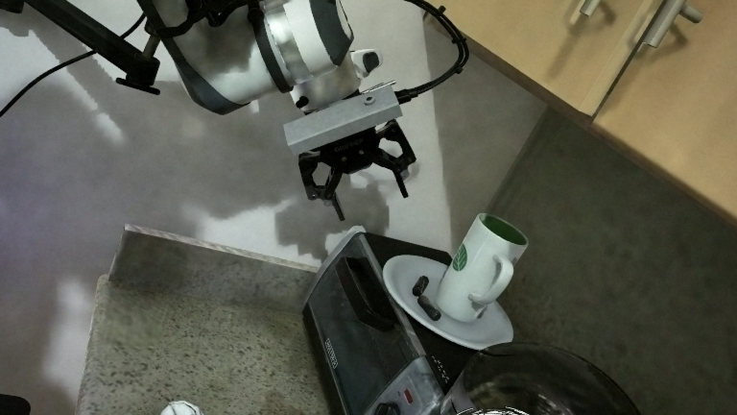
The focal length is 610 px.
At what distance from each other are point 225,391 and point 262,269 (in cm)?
22.9

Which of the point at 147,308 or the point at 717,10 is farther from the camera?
the point at 147,308

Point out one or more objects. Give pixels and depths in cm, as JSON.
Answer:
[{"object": "tall white mug", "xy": [500, 248], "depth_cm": 85.6}]

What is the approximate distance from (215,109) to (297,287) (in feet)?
1.704

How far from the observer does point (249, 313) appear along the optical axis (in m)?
1.074

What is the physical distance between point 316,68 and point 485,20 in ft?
0.782

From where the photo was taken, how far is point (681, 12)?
0.457m

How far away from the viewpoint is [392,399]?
2.606 feet

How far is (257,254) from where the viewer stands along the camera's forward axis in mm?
1054

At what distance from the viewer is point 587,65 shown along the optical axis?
557 mm

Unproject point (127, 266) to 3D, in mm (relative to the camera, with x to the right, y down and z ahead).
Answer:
(-387, 95, 983)

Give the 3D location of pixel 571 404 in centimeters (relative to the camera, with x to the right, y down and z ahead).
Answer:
(20.8, 20.3, 62.9)

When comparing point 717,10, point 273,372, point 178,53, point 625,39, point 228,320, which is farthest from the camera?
point 228,320

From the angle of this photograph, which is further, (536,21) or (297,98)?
(297,98)

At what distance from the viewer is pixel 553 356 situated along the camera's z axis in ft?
2.291

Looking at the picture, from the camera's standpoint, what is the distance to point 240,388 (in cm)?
91.0

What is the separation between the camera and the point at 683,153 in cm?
44.9

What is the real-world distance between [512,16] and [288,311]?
2.179 ft
